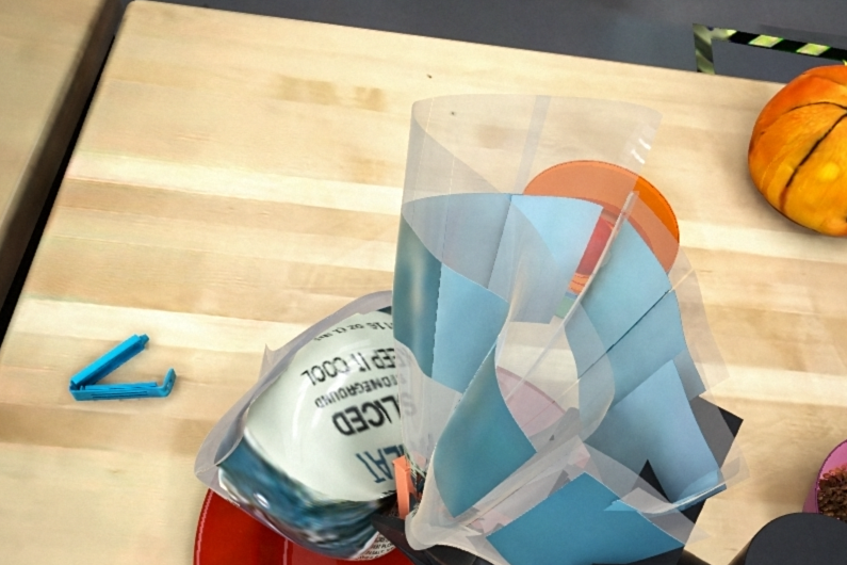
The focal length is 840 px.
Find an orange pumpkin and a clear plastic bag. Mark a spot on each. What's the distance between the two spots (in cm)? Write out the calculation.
Orange pumpkin: at (807, 146), depth ≈ 63.5 cm
Clear plastic bag: at (562, 371), depth ≈ 24.6 cm
Offset across the image ≈ 26.3 cm
Depth offset = 63.5 - 24.6 = 38.9 cm
Total distance = √(offset across the image² + depth offset²) = √(26.3² + 38.9²) = 47.0 cm
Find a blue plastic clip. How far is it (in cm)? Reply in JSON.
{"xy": [107, 366], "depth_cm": 55.9}
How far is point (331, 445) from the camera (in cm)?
41.7
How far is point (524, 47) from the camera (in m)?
2.18
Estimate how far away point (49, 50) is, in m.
0.69
